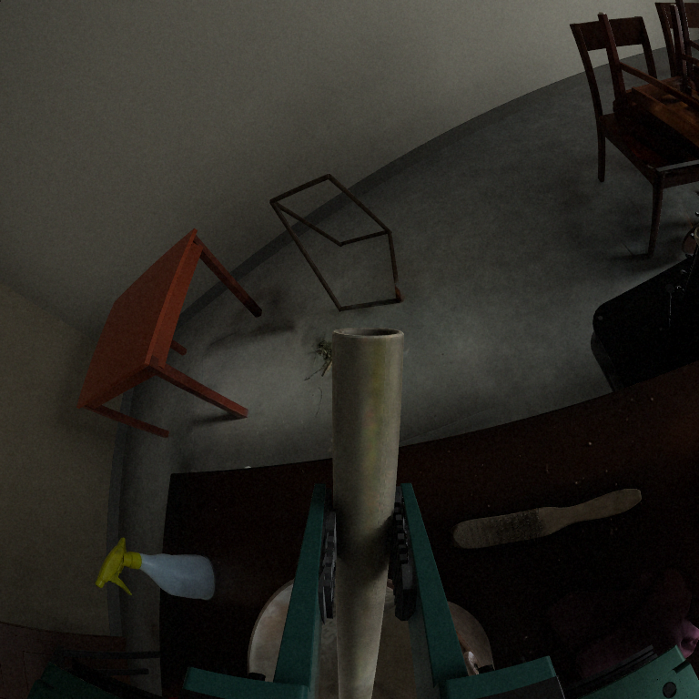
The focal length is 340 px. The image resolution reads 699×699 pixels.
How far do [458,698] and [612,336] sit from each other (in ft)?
2.82

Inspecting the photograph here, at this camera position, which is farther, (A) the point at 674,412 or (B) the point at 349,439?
(A) the point at 674,412

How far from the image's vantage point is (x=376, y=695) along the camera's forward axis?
261 millimetres

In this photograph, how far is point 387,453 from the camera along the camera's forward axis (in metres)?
0.10

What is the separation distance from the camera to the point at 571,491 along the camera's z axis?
0.30 m

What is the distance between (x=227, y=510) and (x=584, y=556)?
1.858 feet

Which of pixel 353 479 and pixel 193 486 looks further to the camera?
pixel 193 486

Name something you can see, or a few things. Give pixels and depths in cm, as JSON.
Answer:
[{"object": "white spray bottle", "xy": [188, 582], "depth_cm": 45.4}, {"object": "off-white pipe", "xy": [357, 415], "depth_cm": 9.6}, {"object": "wooden wire brush", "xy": [520, 525], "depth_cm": 30.9}]

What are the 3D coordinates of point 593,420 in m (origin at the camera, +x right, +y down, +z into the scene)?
(0.282, 0.081, 0.323)

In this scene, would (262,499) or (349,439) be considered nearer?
(349,439)

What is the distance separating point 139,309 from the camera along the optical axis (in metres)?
1.42

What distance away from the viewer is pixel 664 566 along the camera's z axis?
199 millimetres

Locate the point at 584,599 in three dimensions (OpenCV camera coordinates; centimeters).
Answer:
(23.9, 25.3, 22.6)

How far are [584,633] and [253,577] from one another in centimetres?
47.9

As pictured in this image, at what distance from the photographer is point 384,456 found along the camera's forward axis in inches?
3.93

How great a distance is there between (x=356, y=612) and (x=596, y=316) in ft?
2.81

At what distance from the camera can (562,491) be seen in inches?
12.19

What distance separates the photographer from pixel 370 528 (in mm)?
103
